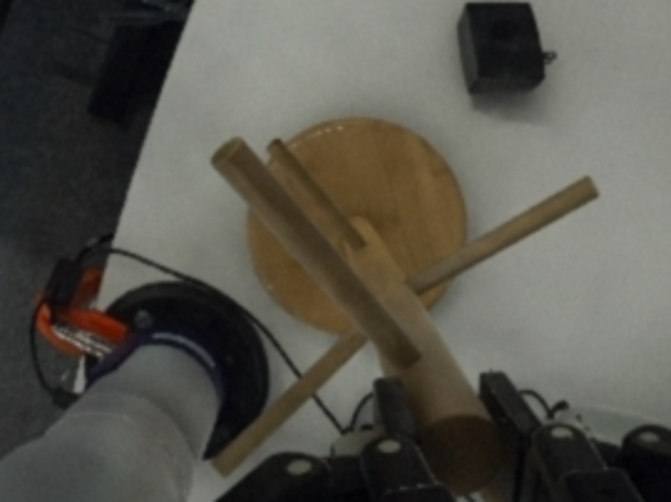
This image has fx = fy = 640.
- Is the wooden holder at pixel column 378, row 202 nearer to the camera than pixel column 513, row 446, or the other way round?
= pixel column 513, row 446
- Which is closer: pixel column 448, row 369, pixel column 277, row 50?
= pixel column 448, row 369
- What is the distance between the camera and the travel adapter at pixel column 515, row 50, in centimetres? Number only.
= 43.1
